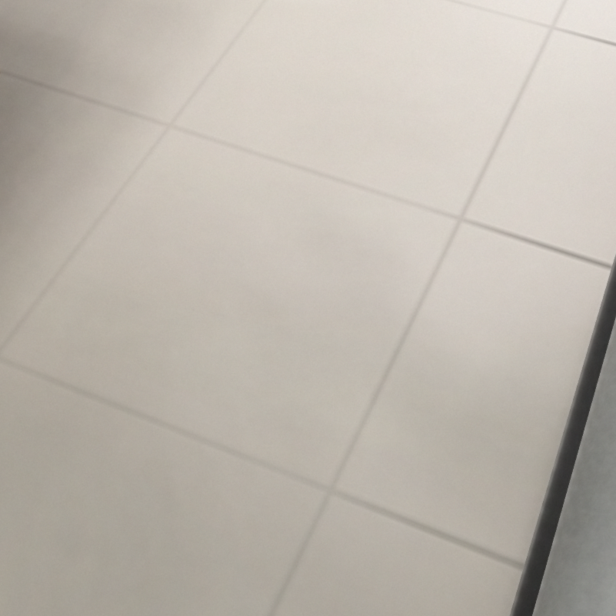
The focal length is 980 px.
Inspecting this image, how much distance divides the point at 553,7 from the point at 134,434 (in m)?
0.67

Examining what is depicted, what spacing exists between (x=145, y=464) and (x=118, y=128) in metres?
0.38

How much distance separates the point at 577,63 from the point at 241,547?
628 millimetres

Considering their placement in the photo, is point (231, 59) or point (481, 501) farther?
point (231, 59)

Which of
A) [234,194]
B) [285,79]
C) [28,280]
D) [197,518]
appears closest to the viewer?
[197,518]

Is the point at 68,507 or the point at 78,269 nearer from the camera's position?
the point at 68,507

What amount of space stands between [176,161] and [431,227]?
0.25 meters

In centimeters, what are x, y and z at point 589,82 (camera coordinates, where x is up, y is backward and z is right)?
(23.0, -100.7, 28.8)

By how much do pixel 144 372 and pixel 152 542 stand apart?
15.0 centimetres

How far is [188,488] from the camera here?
735 mm

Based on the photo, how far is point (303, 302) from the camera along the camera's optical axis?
0.84m

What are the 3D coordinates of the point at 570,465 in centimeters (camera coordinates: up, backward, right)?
(-10.4, -63.6, 17.3)

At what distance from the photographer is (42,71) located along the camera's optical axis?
102.1cm

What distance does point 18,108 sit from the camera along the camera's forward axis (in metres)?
0.99

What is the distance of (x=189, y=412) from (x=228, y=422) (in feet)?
0.11

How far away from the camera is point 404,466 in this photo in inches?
29.31

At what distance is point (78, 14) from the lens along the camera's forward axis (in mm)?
1077

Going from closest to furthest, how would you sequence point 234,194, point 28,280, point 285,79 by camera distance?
point 28,280 → point 234,194 → point 285,79

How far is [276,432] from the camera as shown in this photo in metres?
0.76

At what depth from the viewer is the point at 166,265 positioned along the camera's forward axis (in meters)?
0.87

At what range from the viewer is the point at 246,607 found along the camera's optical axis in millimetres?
679

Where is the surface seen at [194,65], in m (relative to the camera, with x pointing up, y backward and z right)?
(0.250, -1.026, -0.118)

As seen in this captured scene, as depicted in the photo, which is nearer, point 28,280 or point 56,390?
point 56,390
